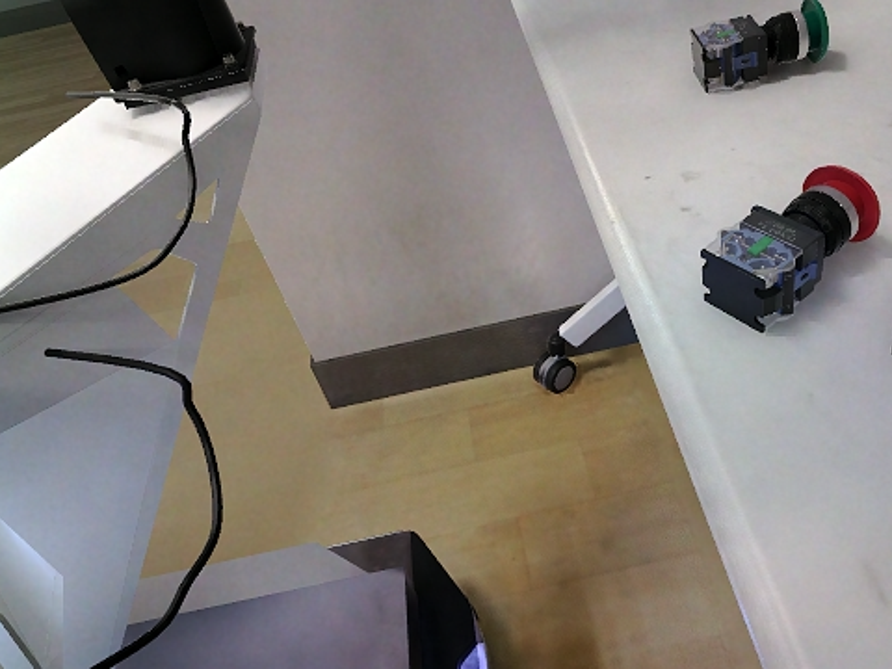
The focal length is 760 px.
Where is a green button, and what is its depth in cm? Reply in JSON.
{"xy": [716, 69], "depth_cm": 46.4}
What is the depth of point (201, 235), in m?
0.513
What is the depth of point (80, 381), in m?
0.450
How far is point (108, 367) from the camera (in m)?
0.465
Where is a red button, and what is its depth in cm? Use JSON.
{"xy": [772, 264], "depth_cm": 30.2}
